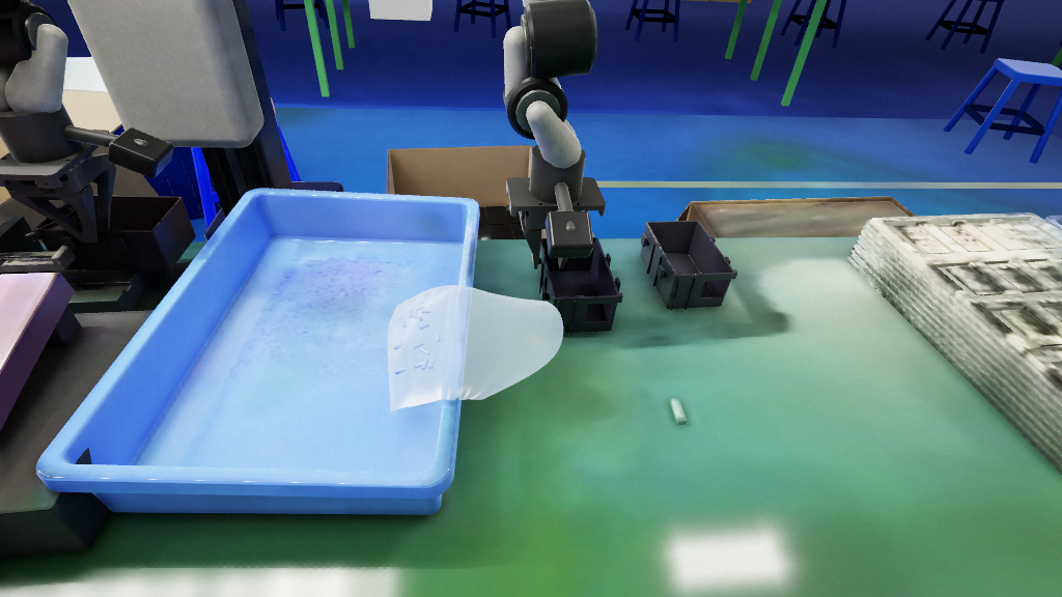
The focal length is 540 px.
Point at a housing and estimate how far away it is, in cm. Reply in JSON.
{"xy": [687, 254], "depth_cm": 79.2}
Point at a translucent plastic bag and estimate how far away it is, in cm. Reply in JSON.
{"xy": [491, 345], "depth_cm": 53.1}
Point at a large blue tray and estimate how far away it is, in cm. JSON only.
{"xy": [308, 349], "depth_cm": 59.9}
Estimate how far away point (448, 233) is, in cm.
76.0
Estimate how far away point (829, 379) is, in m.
0.617
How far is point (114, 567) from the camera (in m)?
0.421
